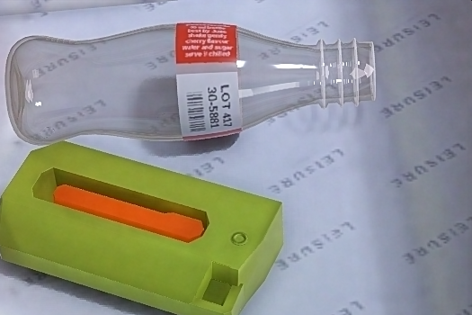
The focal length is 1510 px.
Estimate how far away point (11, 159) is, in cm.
43.4
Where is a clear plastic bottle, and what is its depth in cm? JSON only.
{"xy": [72, 98], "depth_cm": 41.6}
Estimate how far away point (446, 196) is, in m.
0.41
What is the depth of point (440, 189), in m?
0.41
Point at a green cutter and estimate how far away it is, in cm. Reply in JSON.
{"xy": [191, 244], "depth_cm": 38.6}
